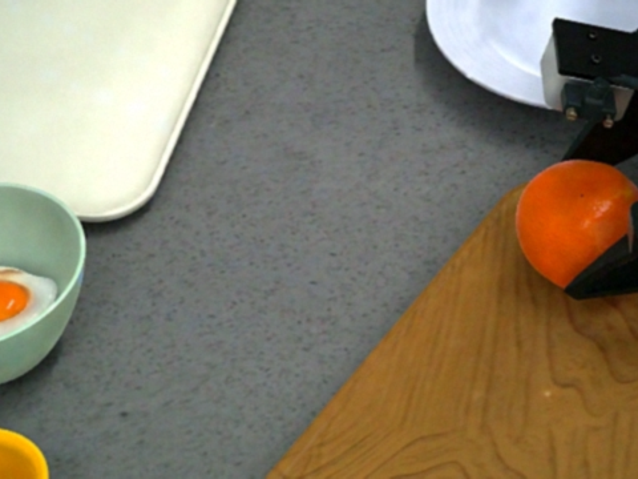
Prompt: If you measured from the camera, would the point at (x=626, y=262) or the point at (x=124, y=35) be closer? Reply in plain English.
Response: Should be the point at (x=626, y=262).

Prompt: Say the depth of the point at (x=469, y=430). Reply in plain English.
Response: It's 4.1ft away.

Prompt: The point at (x=12, y=281) is how far from the camera? Reply in plain English.
Response: It's roughly 4.5ft from the lens.

Prompt: Given the point at (x=375, y=48) and the point at (x=262, y=409), return the one farther from the camera. Reply in plain English.
Response: The point at (x=375, y=48) is further.

Prompt: Distance of the point at (x=311, y=233) from the lens? Reply in plain English.
Response: 4.6ft.

Prompt: What distance is there between the point at (x=124, y=35) and the point at (x=469, y=430)? Reply in plain English.
Response: Just about 1.4ft.

Prompt: Between the point at (x=12, y=281) and the point at (x=375, y=48), what's the distance? Reply in plain English.
Response: About 1.0ft.

Prompt: how far away is the point at (x=626, y=262) from the point at (x=262, y=409)
Reply in plain English.
Response: Somewhere around 0.7ft.

